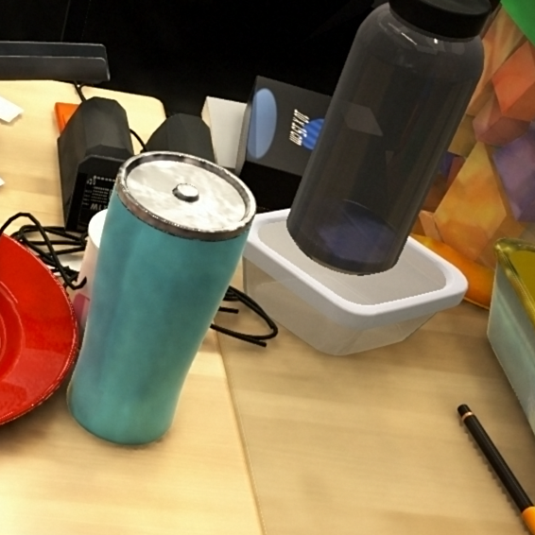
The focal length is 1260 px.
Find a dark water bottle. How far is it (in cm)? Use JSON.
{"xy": [337, 209], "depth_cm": 91.2}
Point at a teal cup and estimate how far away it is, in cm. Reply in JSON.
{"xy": [147, 353], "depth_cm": 78.4}
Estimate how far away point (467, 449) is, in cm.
91.6
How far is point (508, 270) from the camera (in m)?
0.976
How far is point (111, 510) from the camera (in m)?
0.789
